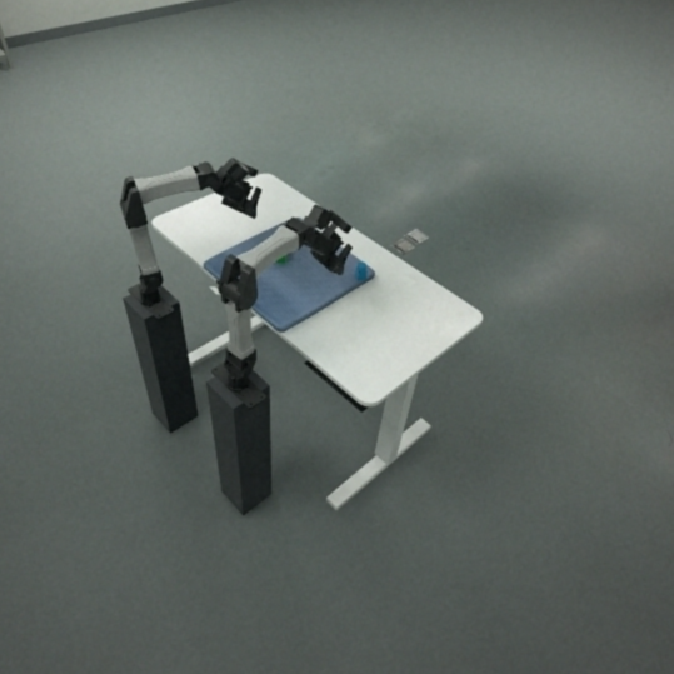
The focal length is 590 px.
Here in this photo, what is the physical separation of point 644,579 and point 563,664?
1.599ft

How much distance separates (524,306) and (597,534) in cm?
130.2

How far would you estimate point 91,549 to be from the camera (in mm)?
2125

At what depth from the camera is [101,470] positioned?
2344 millimetres

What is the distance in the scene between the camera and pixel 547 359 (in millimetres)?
2941

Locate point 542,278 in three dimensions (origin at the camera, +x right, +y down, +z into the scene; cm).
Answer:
(119.0, -34.1, 338.9)

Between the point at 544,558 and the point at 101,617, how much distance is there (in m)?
1.59

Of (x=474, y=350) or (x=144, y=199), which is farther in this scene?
(x=474, y=350)

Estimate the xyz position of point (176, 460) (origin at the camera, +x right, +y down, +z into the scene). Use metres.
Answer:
(-0.654, 0.506, 2.399)

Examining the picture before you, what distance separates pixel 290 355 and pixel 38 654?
4.976ft

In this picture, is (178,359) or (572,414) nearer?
(178,359)

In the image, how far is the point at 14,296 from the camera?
2983 mm

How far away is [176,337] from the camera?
216.4cm

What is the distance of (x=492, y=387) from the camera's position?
2.79 meters

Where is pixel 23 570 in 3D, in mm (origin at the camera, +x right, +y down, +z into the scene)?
(-1097, 817, 2057)

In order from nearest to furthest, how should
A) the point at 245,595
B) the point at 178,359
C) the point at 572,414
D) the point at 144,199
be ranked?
1. the point at 144,199
2. the point at 245,595
3. the point at 178,359
4. the point at 572,414

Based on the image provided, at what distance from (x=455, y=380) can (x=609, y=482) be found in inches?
30.68

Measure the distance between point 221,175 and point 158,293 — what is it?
492 mm

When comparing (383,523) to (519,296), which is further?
(519,296)

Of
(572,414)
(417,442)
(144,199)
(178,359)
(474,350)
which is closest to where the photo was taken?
(144,199)

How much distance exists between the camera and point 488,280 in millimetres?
3339

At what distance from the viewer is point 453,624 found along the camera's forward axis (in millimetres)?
2034

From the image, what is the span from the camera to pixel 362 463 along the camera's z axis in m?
2.45
